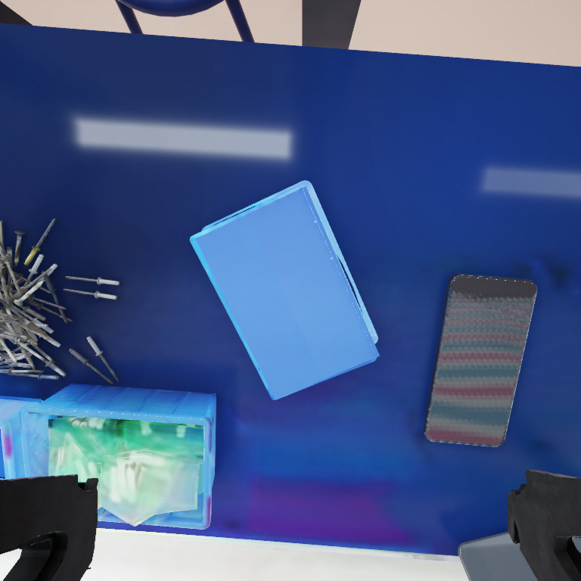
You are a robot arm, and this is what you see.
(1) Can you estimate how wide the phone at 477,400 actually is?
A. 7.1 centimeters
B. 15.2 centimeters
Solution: A
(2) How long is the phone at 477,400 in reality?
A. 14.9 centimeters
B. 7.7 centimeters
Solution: A
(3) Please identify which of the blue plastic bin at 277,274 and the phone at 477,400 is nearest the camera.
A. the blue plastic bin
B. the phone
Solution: A
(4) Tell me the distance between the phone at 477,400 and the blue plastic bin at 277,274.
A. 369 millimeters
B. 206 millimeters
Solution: B
